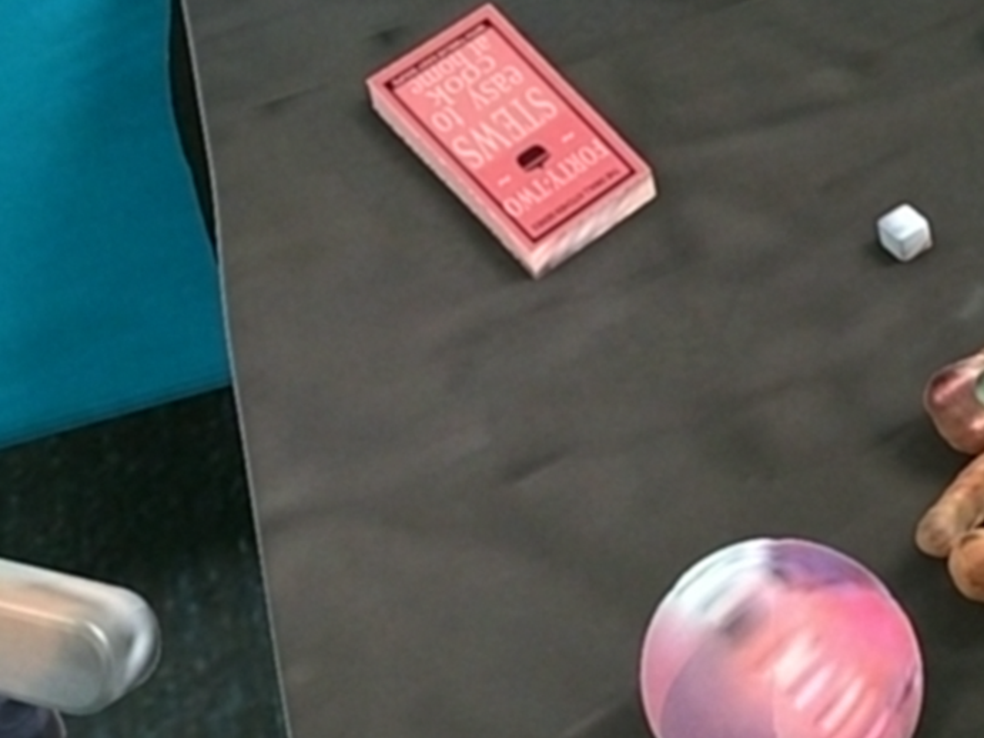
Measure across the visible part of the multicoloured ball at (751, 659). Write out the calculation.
True span ≈ 10.9 cm
Opposite edges: (642, 659), (919, 659)
Span in pixels = 919 - 642 = 277 px
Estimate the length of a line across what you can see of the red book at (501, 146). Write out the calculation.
True span ≈ 8.2 cm
Opposite edges: (455, 191), (567, 84)
Span in pixels = sqrt((567 - 455)^2 + (191 - 84)^2) = 155 px
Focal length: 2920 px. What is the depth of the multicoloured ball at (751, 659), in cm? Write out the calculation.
Distance from the camera = focal length * true span / span in pixels = 2920 * 10.9 / 277 = 114.9 cm
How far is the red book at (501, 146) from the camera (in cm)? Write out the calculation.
Distance from the camera = focal length * true span / span in pixels = 2920 * 8.2 / 155 = 154.5 cm
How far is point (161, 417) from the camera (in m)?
2.19
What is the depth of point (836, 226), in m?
1.42
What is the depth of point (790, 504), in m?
1.30
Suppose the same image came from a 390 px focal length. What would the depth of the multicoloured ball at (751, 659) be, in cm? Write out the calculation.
Distance from the camera = focal length * true span / span in pixels = 390 * 10.9 / 277 = 15.3 cm
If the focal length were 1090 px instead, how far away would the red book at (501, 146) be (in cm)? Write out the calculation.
Distance from the camera = focal length * true span / span in pixels = 1090 * 8.2 / 155 = 57.7 cm
